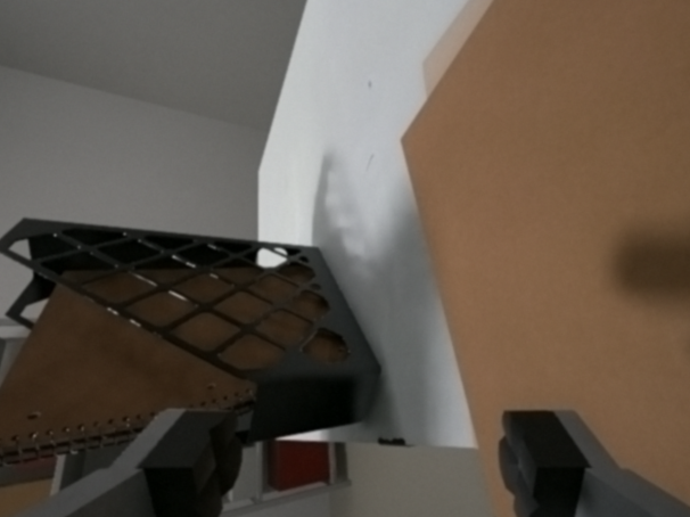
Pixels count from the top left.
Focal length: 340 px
Measured against the claw, the black book holder @ 309,386 lies left.
In the gripper's forward direction, the gap from the tips to the black book holder @ 309,386 measures 16.7cm.
Relative to the jaws and in their own frame, the brown spiral book @ 11,459 is 24.3cm to the left, 12.5cm down and 11.3cm forward.
Measured from the fingertips, the point at 593,347 is 9.2cm away.
In the photo, the point at 474,170 is found to the right of the gripper.
